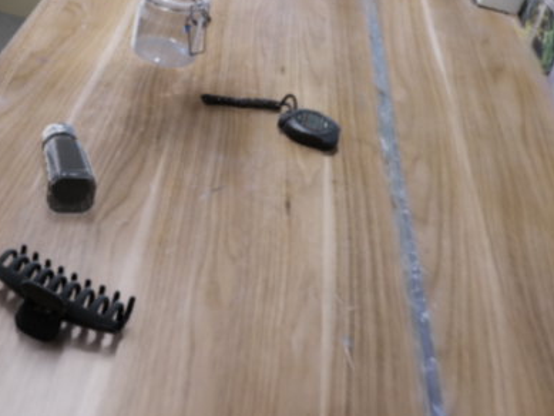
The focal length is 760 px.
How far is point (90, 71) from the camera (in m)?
0.886
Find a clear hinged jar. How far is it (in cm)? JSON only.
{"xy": [180, 2], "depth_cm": 80.9}
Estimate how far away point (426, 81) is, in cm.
104.9
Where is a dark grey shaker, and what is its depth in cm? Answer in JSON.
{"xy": [70, 171], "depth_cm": 66.3}
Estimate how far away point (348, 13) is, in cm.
117.9
